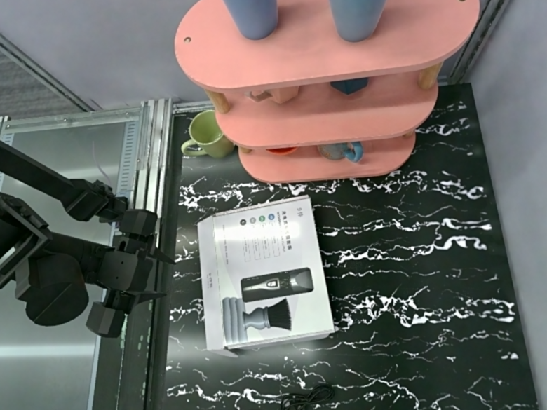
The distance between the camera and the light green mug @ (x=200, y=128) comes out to 31.3 in.
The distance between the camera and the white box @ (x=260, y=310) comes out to 25.0 in.
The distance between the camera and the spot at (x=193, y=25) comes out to 19.0 in.
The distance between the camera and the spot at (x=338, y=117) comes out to 23.0 in.
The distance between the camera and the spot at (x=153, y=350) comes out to 28.6 in.
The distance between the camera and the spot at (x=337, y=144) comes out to 26.1 in.
